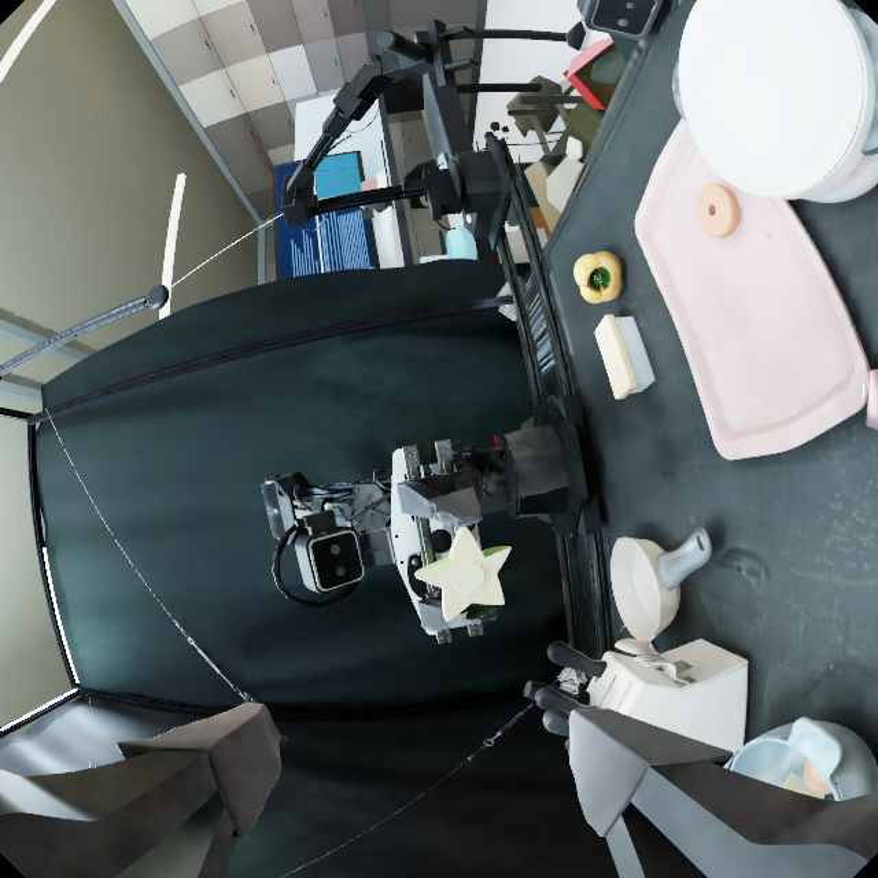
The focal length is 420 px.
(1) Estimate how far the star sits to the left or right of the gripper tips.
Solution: 15 mm to the right
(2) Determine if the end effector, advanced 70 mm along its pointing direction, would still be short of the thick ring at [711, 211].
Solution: Yes
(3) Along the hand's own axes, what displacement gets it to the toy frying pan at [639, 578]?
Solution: 233 mm to the right; 65 mm down; 348 mm forward
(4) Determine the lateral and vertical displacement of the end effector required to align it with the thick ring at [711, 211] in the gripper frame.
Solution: 182 mm to the right; 224 mm up
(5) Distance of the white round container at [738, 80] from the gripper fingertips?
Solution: Around 272 mm
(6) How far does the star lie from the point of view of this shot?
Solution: Around 202 mm
